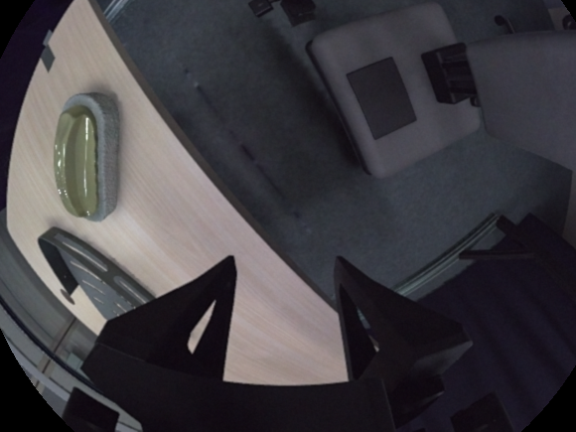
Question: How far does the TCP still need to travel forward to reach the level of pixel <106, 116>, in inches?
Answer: 3 in

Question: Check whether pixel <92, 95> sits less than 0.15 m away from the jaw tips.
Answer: nope

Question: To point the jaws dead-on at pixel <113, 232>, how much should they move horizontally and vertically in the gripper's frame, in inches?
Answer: 8 in left, then 2 in down

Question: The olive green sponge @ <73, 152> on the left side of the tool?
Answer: yep

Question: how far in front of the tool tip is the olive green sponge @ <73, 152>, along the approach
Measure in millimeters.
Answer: 46 mm

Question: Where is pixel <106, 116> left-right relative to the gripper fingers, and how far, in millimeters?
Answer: 155 mm left

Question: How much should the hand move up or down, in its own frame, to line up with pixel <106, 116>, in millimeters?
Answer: 86 mm up

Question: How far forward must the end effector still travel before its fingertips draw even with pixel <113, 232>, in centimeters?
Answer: 9 cm

